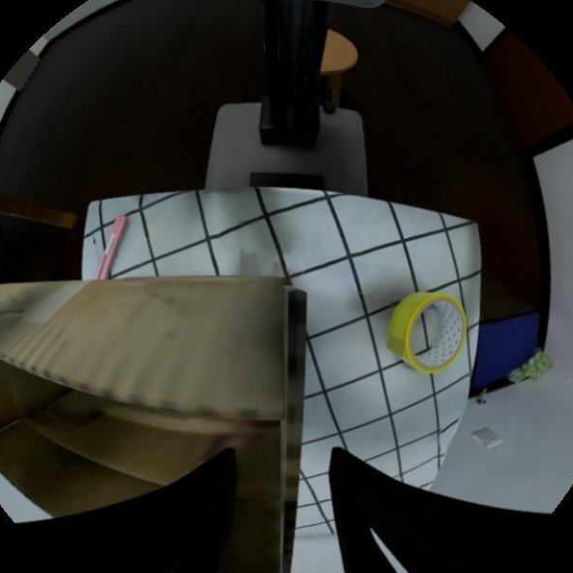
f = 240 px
Query: Is the fingertip distance to the pink utility knife shorter than 20 inches?
Result: yes
Query: To aim the TCP right at pixel column 316, row 465, is that up or down in the image?
Result: Down, in its own frame.
Query: How far forward of the tool tip is pixel column 423, row 413, along the tool axis? [inches]
Result: 8.2 inches in the pointing direction.
Query: Where's pixel column 316, row 465 relative to the claw, left or right?
Result: Pretty sure it's right.
